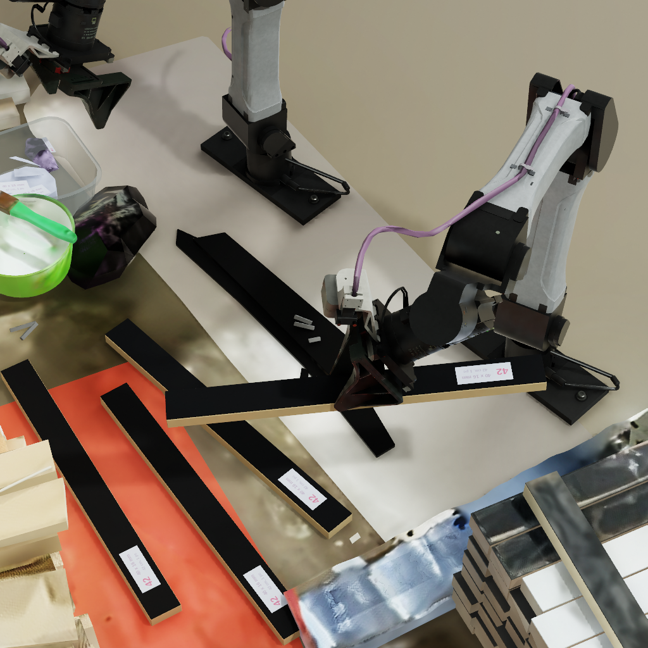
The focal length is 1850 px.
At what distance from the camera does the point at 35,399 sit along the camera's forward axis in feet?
7.663

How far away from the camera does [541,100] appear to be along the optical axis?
2.037 m

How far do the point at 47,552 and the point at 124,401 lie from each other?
468 millimetres

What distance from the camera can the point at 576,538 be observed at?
6.354ft

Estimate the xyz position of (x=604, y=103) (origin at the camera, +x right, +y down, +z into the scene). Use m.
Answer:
(0.308, -0.242, 2.028)

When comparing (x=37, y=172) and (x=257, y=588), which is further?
(x=37, y=172)

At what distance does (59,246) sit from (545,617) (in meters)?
0.910

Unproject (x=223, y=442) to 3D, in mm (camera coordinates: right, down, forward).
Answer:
(-125, 148, 2299)

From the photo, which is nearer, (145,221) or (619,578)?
(619,578)

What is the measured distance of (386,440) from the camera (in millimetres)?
2303

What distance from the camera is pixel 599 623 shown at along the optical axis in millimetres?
1900

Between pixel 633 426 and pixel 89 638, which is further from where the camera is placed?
pixel 633 426

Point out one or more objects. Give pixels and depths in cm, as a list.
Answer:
- black edging strip [259, 284]: 245.7 cm
- black wooden slat [317, 390]: 204.6 cm
- green handled brush [11, 202]: 246.3 cm
- dark grey slat [572, 531]: 194.1 cm

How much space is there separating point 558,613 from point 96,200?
95.1 cm

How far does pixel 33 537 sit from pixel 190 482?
405 mm

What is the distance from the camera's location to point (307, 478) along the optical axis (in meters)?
2.255

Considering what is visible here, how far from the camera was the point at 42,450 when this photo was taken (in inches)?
75.69

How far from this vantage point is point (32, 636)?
183.4 cm
